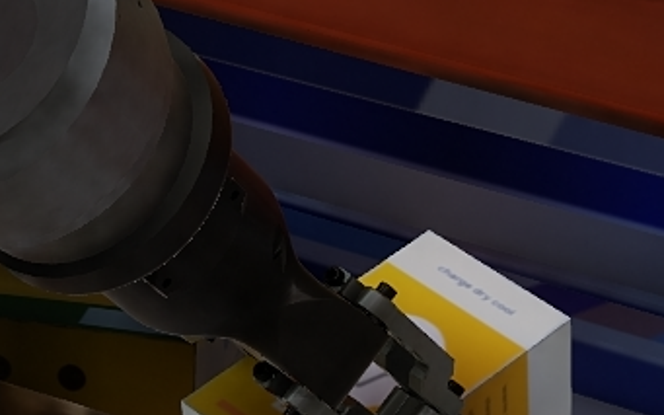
<question>Tell me how far it is between the long tube light box @ 349,117 and the spot at pixel 351,283. Use meters. Answer in a sentence.</question>
<answer>The long tube light box @ 349,117 and the spot at pixel 351,283 sit about 0.66m from each other.</answer>
<question>Estimate depth: the spot at pixel 476,252. Use meters. Answer in a sentence.</question>
<answer>The picture puts the spot at pixel 476,252 at a depth of 1.38m.</answer>
<question>From this vantage point, how far off is the long tube light box @ 349,117, in meters? Answer in a sentence.</question>
<answer>The long tube light box @ 349,117 appears at a camera distance of 1.40m.</answer>
